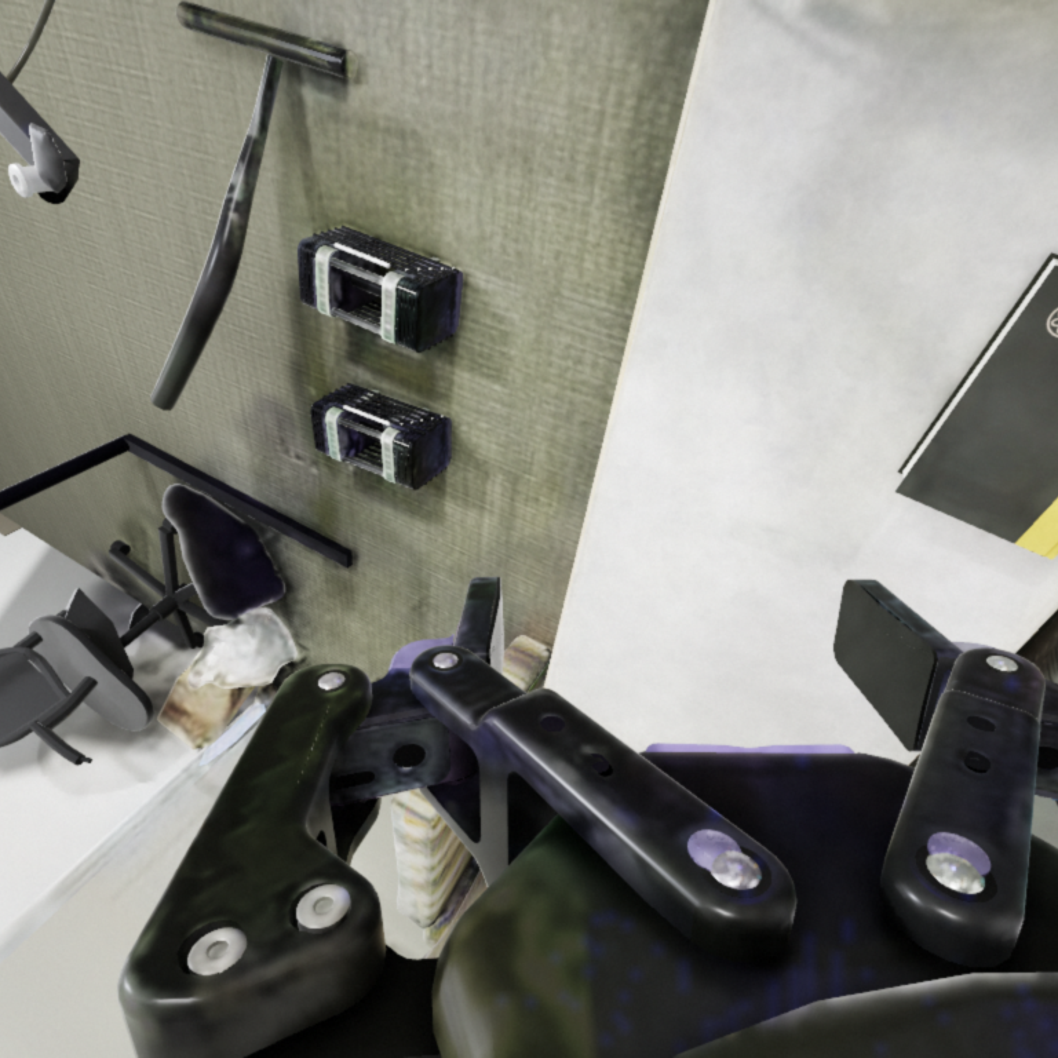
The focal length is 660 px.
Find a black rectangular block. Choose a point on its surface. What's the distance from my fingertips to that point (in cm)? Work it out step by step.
Where the fingertips would meet: pixel (661, 593), depth ≈ 17.0 cm
Black rectangular block: pixel (334, 424), depth ≈ 159.3 cm
Forward = object depth - fingertip depth = 159.3 - 17.0 = 142.3 cm
Right of the fingertips ≈ -51.0 cm
Down from the fingertips ≈ -26.7 cm
Distance = √(forward² + right² + down²) = √(142.3² + (-51.0)² + (-26.7)²) = 153.5 cm
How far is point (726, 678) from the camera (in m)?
1.020
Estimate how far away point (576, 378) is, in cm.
139.1
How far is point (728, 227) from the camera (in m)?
0.689
